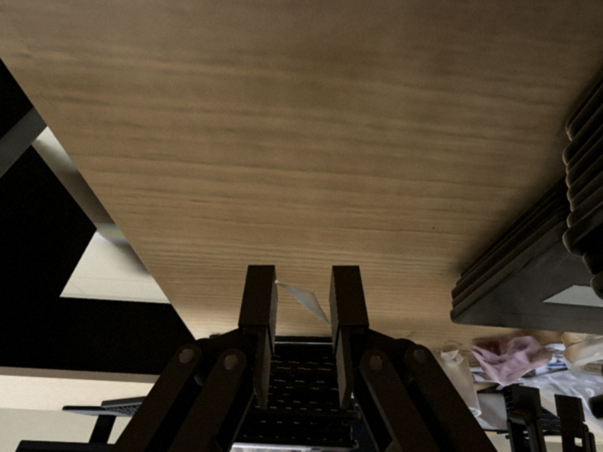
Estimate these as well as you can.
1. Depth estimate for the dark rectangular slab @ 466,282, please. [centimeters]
18.5 cm
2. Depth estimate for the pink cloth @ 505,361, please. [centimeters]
29.4 cm
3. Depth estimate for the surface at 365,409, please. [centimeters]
7.6 cm
